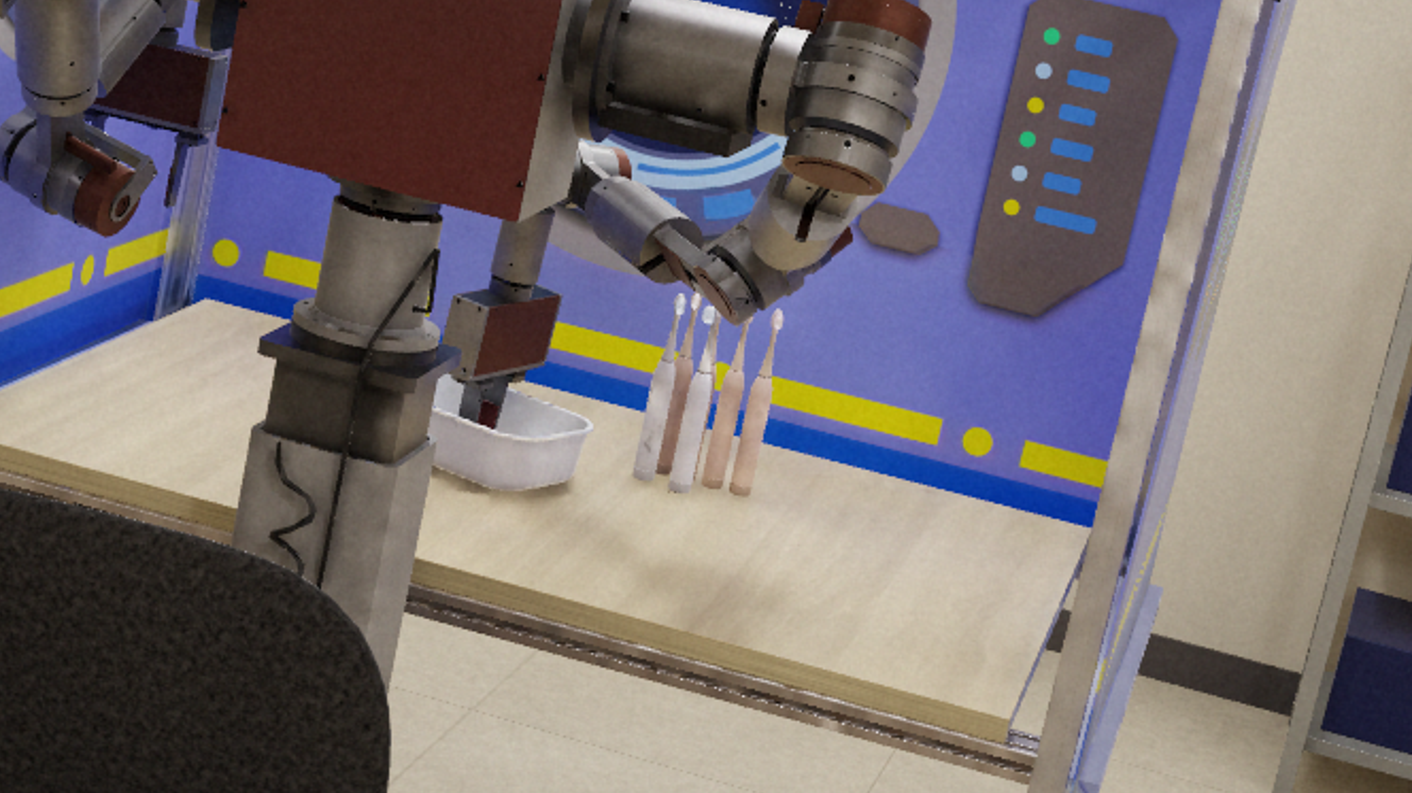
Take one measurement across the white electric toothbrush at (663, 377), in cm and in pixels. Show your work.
Physical size ~ 21.1 cm
Edge pixels: (642, 480), (682, 293)
Size in the image = sqrt((682 - 642)**2 + (480 - 293)**2) = 191 px
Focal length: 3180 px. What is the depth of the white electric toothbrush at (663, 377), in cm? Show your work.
Depth = focal length * physical size / size in the image = 3180 * 21.1 / 191 = 351.3 cm
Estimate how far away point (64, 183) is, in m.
3.170
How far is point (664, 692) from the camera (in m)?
5.079
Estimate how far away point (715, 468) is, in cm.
347.0
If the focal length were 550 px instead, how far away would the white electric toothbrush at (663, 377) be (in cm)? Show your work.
Depth = focal length * physical size / size in the image = 550 * 21.1 / 191 = 60.8 cm
